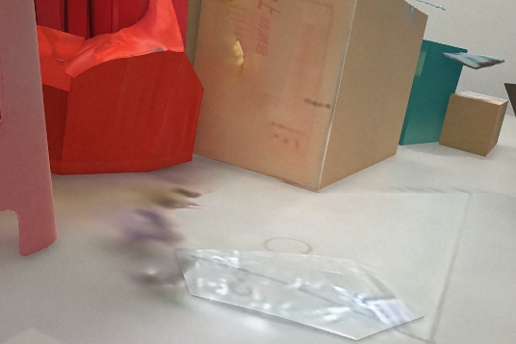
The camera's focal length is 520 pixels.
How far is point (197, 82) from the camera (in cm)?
97.2
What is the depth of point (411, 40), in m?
1.343
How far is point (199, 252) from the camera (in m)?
0.666
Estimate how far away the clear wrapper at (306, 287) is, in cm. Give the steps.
Actual size ≈ 31.2 cm
Edges: (176, 251), (419, 318)
Apparent size = √((419 - 176)² + (318 - 251)²) = 252 px
Distance = focal length · actual size / apparent size = 520 · 31.2 / 252 = 64.4 cm
